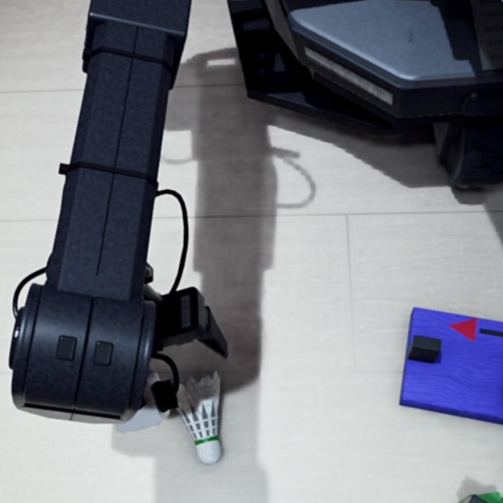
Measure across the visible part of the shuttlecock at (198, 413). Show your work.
Real size ≈ 8.3 cm
Opposite edges: (198, 380), (198, 458)
Apparent size = 458 - 380 = 78 px
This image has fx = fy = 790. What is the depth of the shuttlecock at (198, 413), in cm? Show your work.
Distance = focal length * real size / apparent size = 790 * 8.3 / 78 = 84.1 cm
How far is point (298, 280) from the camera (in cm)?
92.4
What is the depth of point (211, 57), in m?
1.069
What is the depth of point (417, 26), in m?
0.740
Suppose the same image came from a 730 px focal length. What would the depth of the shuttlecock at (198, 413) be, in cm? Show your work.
Distance = focal length * real size / apparent size = 730 * 8.3 / 78 = 77.7 cm
